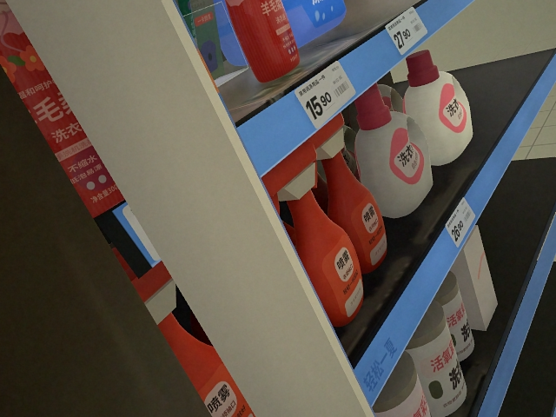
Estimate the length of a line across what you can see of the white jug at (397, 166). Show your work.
Physical span ≈ 12.4 cm
Edge pixels: (375, 128), (419, 204)
Apparent span = √((419 - 375)² + (204 - 128)²) = 88 px
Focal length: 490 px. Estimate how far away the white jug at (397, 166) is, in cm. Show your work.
Depth = focal length · physical span / apparent span = 490 · 12.4 / 88 = 69.0 cm
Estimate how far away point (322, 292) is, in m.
0.52
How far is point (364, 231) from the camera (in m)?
0.60
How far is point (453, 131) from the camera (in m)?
0.77
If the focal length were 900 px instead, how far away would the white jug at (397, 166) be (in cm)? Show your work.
Depth = focal length · physical span / apparent span = 900 · 12.4 / 88 = 126.8 cm
